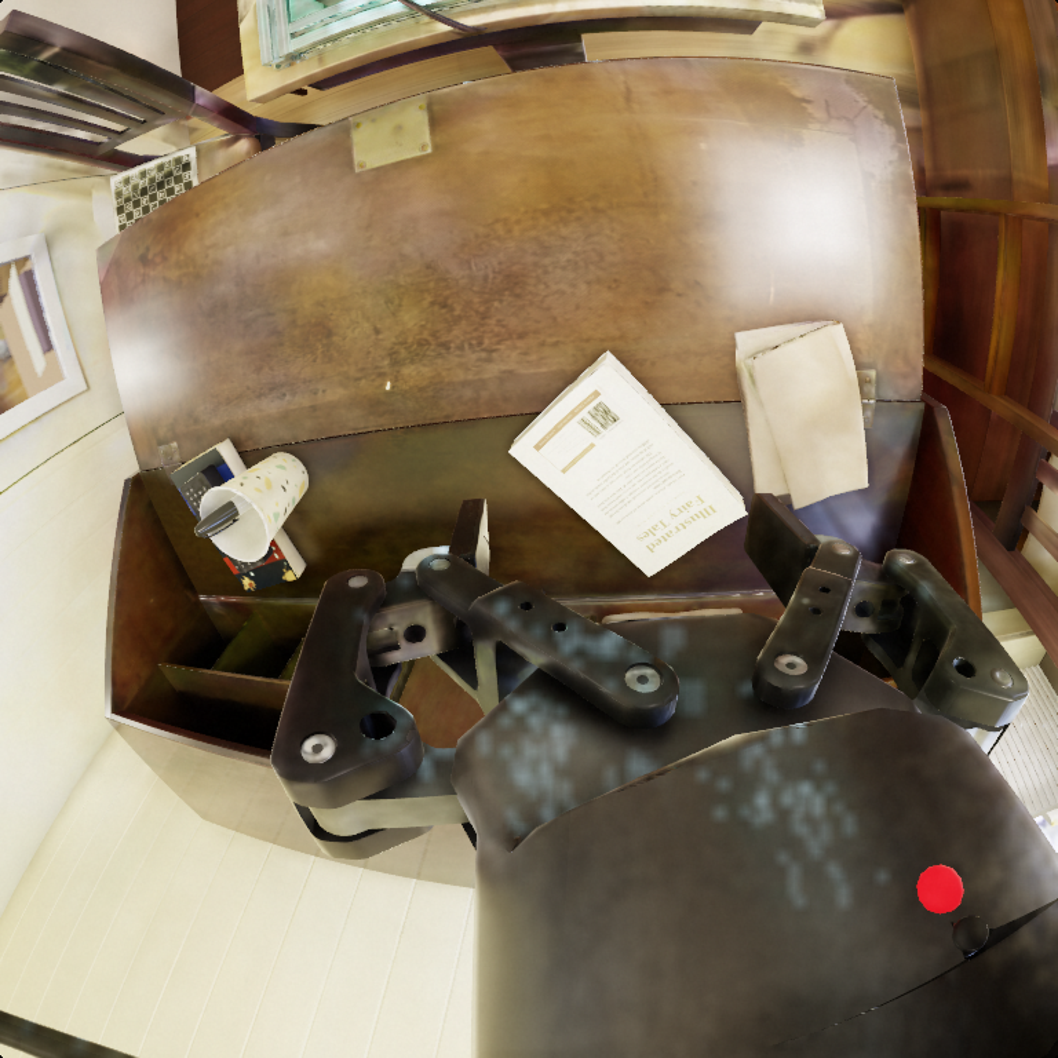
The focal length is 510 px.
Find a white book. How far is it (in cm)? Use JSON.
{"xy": [593, 470], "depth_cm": 46.9}
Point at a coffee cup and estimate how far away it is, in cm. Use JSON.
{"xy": [285, 489], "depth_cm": 49.3}
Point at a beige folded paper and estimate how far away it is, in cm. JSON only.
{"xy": [809, 418], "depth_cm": 42.5}
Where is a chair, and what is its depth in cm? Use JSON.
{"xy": [157, 90], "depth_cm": 38.8}
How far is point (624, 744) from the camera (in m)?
0.07
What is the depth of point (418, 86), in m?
0.89
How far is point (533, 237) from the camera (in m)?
0.40
